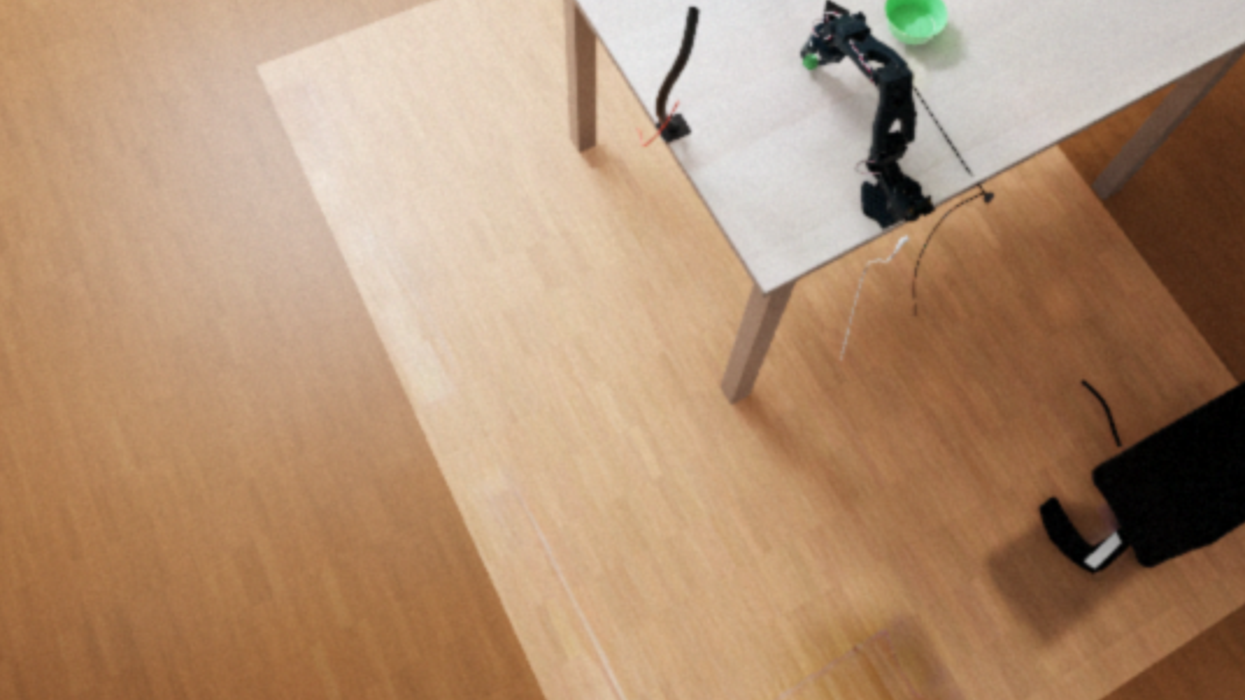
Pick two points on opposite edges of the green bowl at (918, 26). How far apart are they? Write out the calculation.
True span ~ 10.6 cm
Edges: (887, 15), (947, 15)
Span in pixels = 947 - 887 = 60 px
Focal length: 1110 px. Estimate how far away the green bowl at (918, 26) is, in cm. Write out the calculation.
Distance from the camera = focal length * true span / span in pixels = 1110 * 10.6 / 60 = 196.1 cm
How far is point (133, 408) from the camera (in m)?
2.33
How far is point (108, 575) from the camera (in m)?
2.19
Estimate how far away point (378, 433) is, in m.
2.35
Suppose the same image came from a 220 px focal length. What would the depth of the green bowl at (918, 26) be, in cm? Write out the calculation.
Distance from the camera = focal length * true span / span in pixels = 220 * 10.6 / 60 = 38.9 cm
